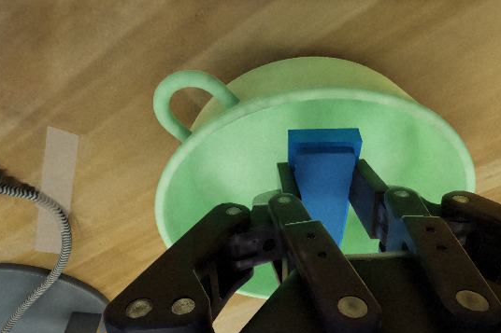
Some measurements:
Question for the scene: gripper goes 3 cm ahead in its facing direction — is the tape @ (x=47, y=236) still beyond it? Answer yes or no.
yes
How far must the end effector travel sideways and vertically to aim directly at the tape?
left by 18.8 cm and down by 7.8 cm
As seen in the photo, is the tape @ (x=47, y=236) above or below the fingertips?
below
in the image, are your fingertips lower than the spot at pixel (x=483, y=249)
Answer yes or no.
no
